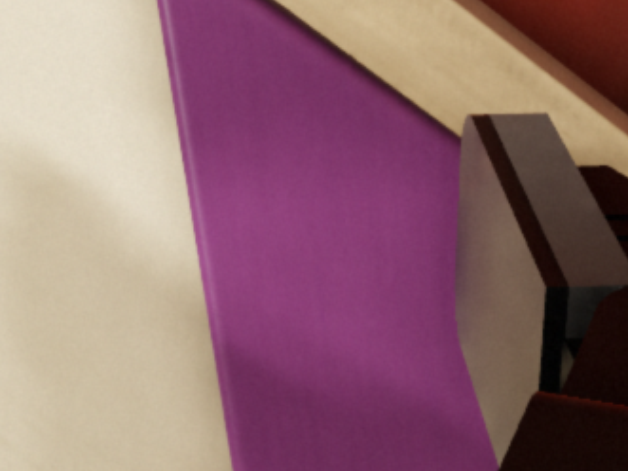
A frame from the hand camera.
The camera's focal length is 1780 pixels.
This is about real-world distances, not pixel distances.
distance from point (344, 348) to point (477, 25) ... 1.5 inches.
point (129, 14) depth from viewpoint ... 7.2 inches.
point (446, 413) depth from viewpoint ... 7.7 inches.
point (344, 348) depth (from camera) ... 7.5 inches.
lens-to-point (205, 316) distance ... 7.8 inches.
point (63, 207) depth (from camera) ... 7.6 inches.
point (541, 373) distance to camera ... 5.0 inches.
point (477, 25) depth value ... 7.0 inches.
